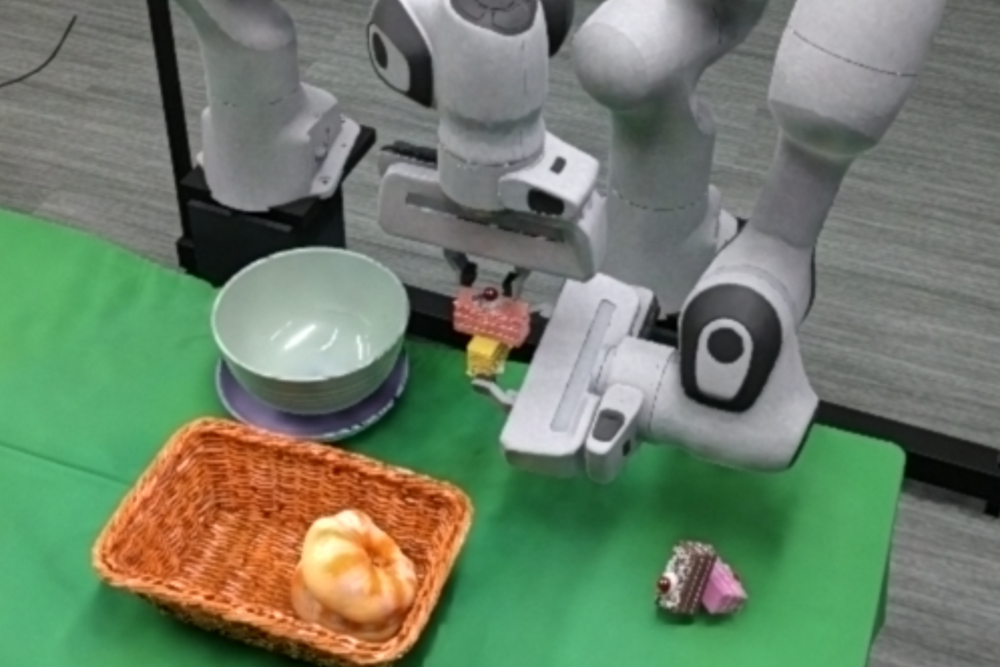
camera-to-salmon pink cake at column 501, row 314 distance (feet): 4
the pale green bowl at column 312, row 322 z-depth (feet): 5
